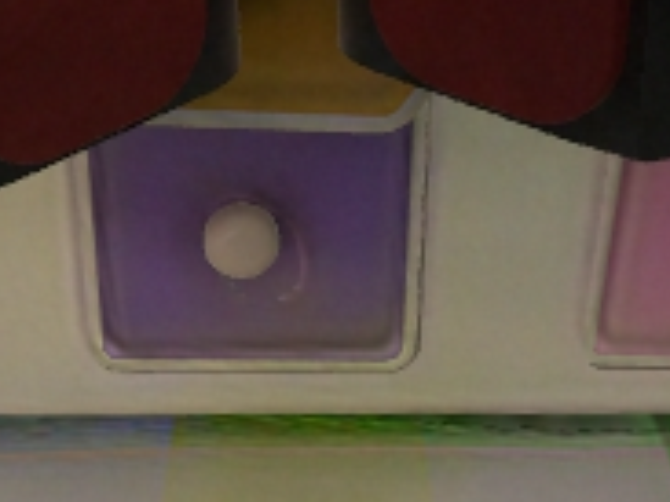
| nearer of pixel (605,500) and pixel (31,115) | pixel (31,115) |
| 3D dist pixel (375,430) to the wooden shape puzzle board at (474,302) | 5 centimetres |
| dist pixel (620,100) to pixel (31,115) | 5 centimetres |
| estimated depth of the wooden shape puzzle board at (474,302) | 24 centimetres |
| depth difference (pixel (375,430) farther than pixel (649,247)) | 4 centimetres |
| spatial distance pixel (170,130) to pixel (448,207) | 5 centimetres |
